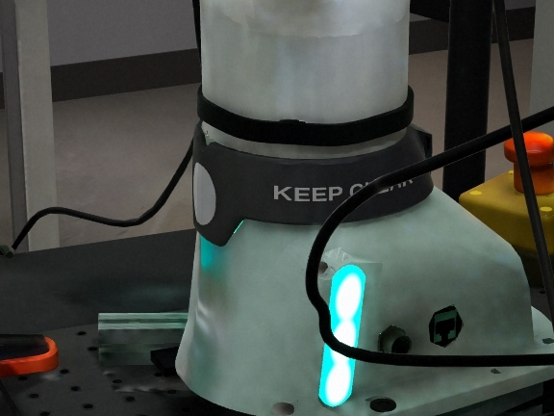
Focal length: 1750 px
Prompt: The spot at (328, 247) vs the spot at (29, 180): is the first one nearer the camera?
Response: yep

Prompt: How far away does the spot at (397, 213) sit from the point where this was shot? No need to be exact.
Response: 0.93 metres

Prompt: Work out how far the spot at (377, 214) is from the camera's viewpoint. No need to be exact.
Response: 0.91 metres

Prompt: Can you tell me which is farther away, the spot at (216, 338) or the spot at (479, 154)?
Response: the spot at (479, 154)

